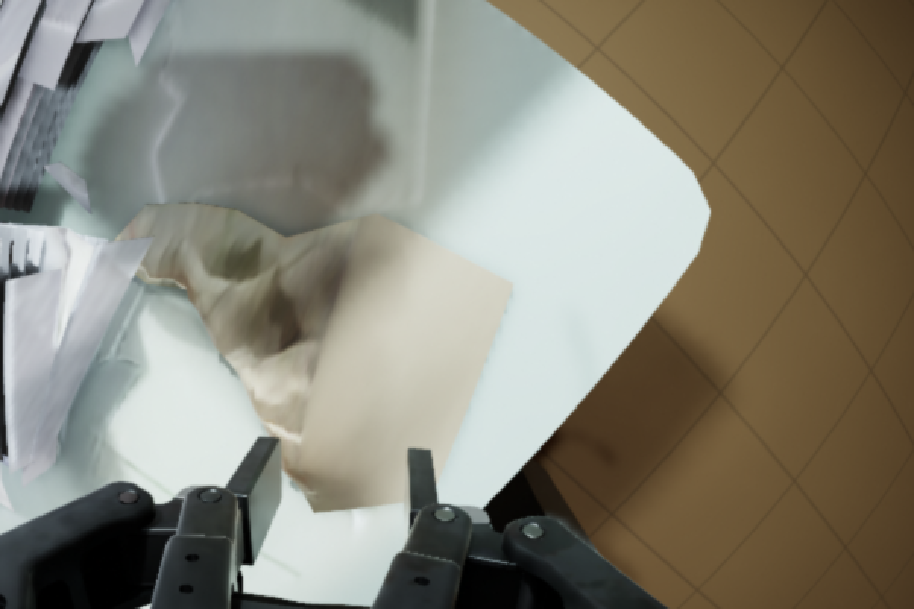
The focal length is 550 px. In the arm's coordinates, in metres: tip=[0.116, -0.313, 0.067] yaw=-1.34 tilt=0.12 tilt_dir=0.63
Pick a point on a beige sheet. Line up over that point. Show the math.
Beige sheet: at (328, 369)
Where the gripper would land: (380, 383)
Gap right in the image ≈ -0.030 m
Gap up in the image ≈ 0.005 m
Image right, in the arm's axes = (cos(yaw), sin(yaw)) = (cos(-1.34), sin(-1.34)) = (0.229, -0.973)
Image up, in the arm's axes = (-sin(yaw), cos(yaw)) = (0.973, 0.229)
Move = gap right × image right + gap up × image up = -0.030 × (0.229, -0.973) + 0.005 × (0.973, 0.229) = (-0.002, 0.030) m
Target = tip + move = (0.116, -0.313) + (-0.002, 0.030) = (0.114, -0.283) m
Length of the move = √((-0.002)² + 0.030²) = 0.030 m
Lined up already (within 0.02 m)? 0.030 ≥ 0.02, so no
